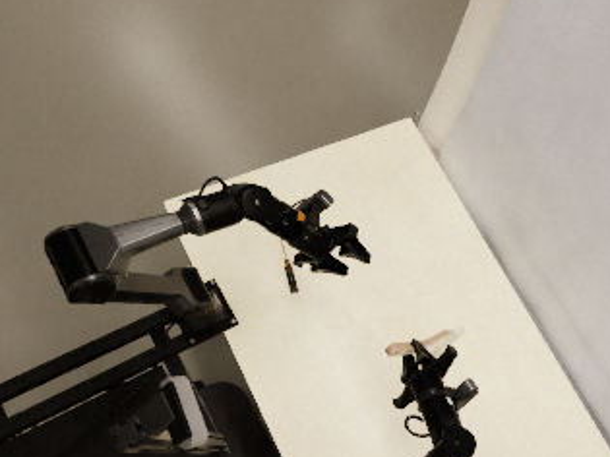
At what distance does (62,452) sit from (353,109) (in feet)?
5.849

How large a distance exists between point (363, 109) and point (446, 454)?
1.901m

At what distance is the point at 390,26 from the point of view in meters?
2.566

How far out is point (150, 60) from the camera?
245.5 cm

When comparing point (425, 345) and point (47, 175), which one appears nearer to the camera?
point (425, 345)

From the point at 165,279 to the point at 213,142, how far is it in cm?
138.6

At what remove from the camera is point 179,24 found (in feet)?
8.357

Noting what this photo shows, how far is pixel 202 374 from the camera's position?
1835 mm

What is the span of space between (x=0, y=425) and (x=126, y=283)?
1.533ft

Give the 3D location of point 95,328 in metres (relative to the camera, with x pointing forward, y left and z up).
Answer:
(1.929, 0.706, -0.381)

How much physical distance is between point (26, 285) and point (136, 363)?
1.082 m

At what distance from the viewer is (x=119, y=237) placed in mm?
762

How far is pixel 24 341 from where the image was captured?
191.8 cm

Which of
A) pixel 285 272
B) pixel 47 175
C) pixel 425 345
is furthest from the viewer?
pixel 47 175

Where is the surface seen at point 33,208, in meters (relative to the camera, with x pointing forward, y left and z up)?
(2.147, 0.959, 0.045)

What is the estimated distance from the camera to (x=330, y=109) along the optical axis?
2.344 metres

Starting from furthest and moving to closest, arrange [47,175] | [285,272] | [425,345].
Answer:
[47,175] → [285,272] → [425,345]

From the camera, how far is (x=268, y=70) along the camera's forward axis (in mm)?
2437

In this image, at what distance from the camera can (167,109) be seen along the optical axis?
7.688ft

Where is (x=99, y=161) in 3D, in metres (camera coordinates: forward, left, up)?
(2.233, 0.756, 0.236)

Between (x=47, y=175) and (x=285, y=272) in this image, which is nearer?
(x=285, y=272)

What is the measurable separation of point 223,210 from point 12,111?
1.872 m
